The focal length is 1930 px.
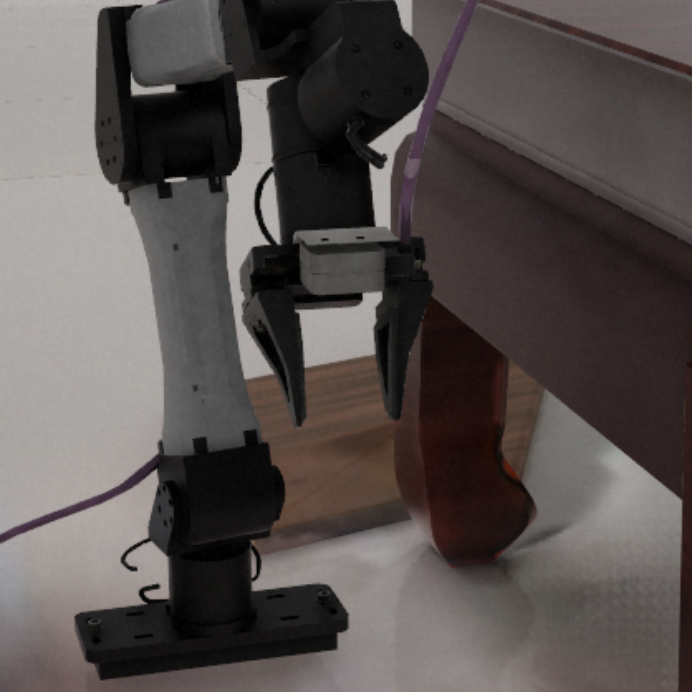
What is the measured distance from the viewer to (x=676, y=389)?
109.0 cm

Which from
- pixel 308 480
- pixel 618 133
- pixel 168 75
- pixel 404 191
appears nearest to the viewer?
pixel 404 191

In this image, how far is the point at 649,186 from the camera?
3.720 feet

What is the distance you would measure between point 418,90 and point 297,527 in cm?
67.7

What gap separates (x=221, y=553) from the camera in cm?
141.5

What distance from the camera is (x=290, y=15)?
113.9cm

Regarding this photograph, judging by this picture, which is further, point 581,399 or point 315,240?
point 581,399

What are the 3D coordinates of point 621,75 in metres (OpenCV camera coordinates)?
(0.165, -0.162, 1.159)

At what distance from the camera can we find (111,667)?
1.408 m

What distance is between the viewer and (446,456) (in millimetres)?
1590

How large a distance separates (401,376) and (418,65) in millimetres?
180

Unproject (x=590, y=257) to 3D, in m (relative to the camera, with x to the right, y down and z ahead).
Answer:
(0.153, -0.055, 1.214)

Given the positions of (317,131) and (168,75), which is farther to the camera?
(168,75)

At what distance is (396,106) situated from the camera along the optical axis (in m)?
1.069

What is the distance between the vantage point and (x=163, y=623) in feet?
4.726

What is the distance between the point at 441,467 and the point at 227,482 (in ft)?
0.878

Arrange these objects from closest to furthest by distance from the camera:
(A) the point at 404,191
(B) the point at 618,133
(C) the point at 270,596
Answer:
(A) the point at 404,191
(B) the point at 618,133
(C) the point at 270,596

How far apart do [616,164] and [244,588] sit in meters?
0.451

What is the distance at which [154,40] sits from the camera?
4.313 ft

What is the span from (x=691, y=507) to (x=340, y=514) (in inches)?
26.28

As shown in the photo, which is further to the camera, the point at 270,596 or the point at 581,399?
the point at 270,596

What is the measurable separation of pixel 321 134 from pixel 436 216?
1.267ft

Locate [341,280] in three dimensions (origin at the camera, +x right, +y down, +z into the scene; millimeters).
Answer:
(-2, -35, 1048)
